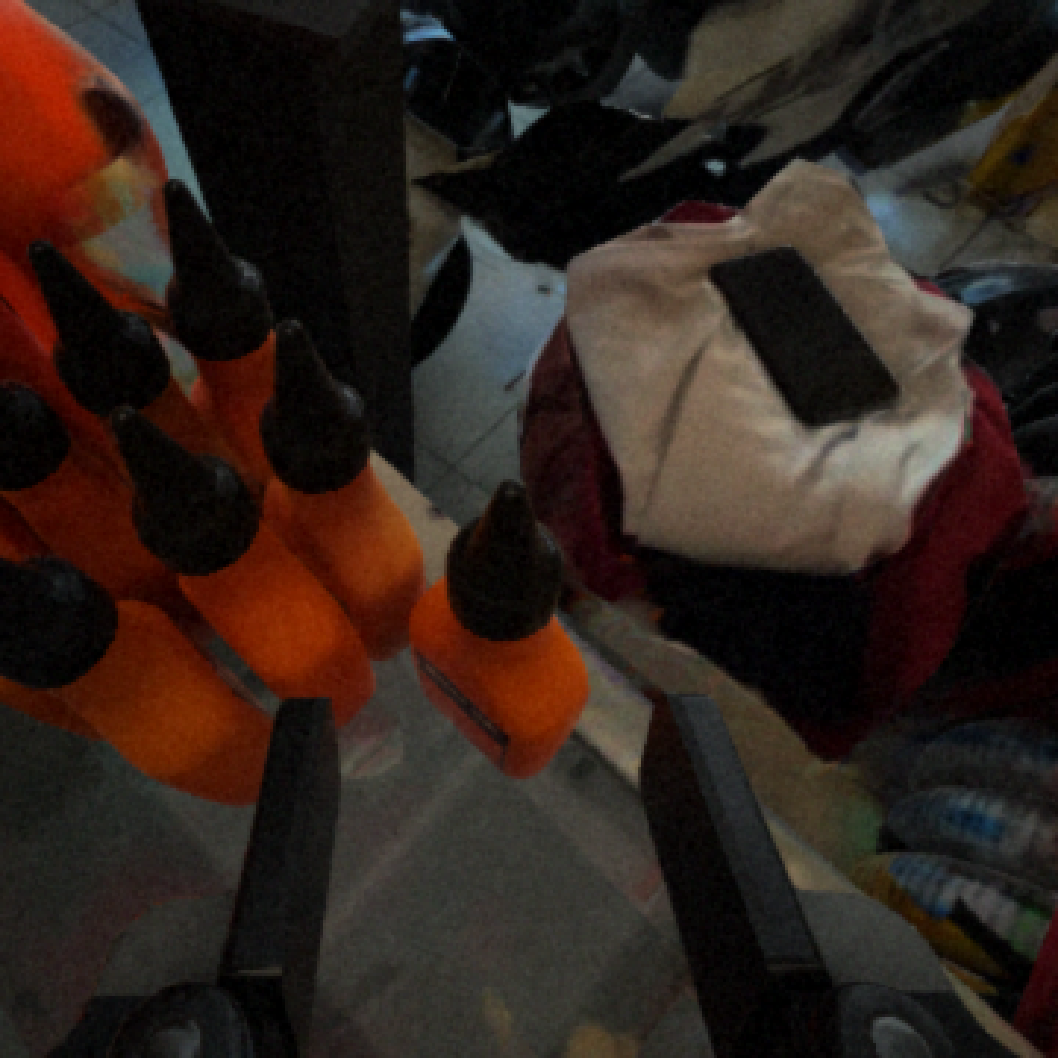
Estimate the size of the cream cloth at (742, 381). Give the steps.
Actual span ≈ 28.5 cm
Edge pixels: (582, 410), (966, 341)
Span in the image = √((966 - 582)² + (410 - 341)²) = 390 px
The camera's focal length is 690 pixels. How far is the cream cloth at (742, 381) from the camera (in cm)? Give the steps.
Distance = focal length · actual span / span in the image = 690 · 28.5 / 390 = 50.4 cm
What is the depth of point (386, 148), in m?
0.581
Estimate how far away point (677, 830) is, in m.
0.090
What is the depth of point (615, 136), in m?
1.239
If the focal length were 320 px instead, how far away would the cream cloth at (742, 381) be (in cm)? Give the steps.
Distance = focal length · actual span / span in the image = 320 · 28.5 / 390 = 23.4 cm
